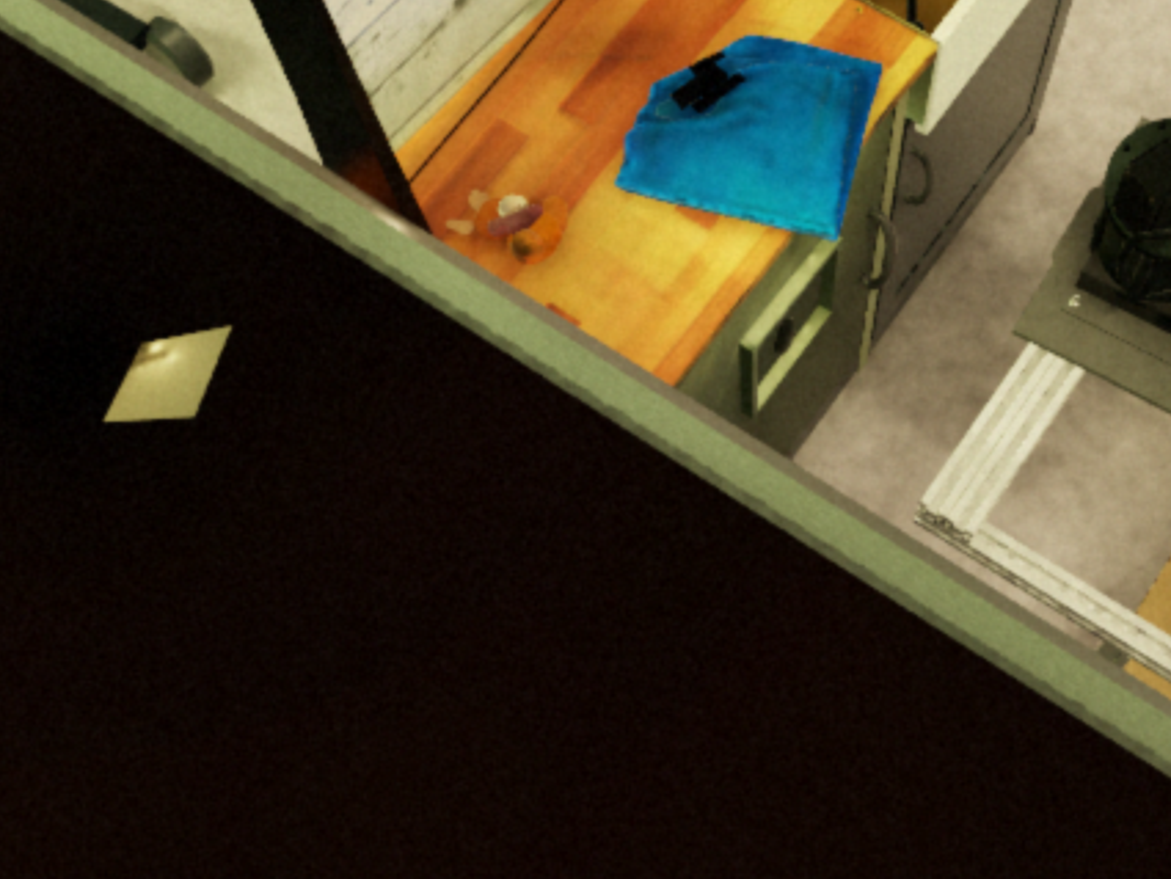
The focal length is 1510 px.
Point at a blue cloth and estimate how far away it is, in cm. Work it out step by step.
Position in the image: (794, 158)
Opposite edges: (647, 100), (859, 153)
Apparent span = √((859 - 647)² + (153 - 100)²) = 219 px
True span ≈ 15.5 cm
Depth = focal length × true span / apparent span = 1510 × 15.5 / 219 = 106.9 cm
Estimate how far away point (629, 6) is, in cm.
110.1
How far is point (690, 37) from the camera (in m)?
1.092
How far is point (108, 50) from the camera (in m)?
0.889
